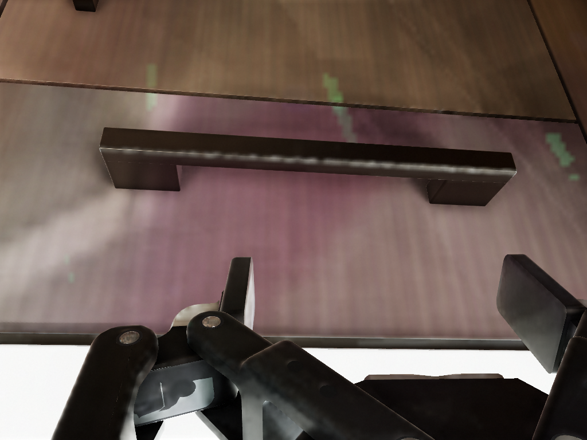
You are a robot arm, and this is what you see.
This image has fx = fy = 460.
(1) Relative to my fingertips, how far to the side is the spot at pixel (30, 102)?
[A] left 17.5 cm [B] right 17.5 cm
Solution: [A]
(2) Relative to my fingertips, how far to the side is the spot at pixel (427, 90)?
[A] right 6.6 cm [B] left 6.6 cm
Solution: [A]
(3) Relative to my fingertips, how far to the side is the spot at pixel (415, 132)?
[A] right 5.2 cm [B] left 5.2 cm
Solution: [A]
(4) Up or down from the gripper's aim in the wrist cam: how far to the spot at pixel (427, 90)?
[A] up 4.9 cm [B] down 4.9 cm
Solution: [A]
(5) what is distance of the spot at pixel (415, 132) to the camera
[A] 13.7 cm [B] 28.8 cm [C] 60.8 cm [D] 128.3 cm
Solution: [B]
(6) Up-down offset from the TCP line to the spot at pixel (30, 102), per the wrist camera?
[A] down 4.7 cm [B] up 4.7 cm
Solution: [B]
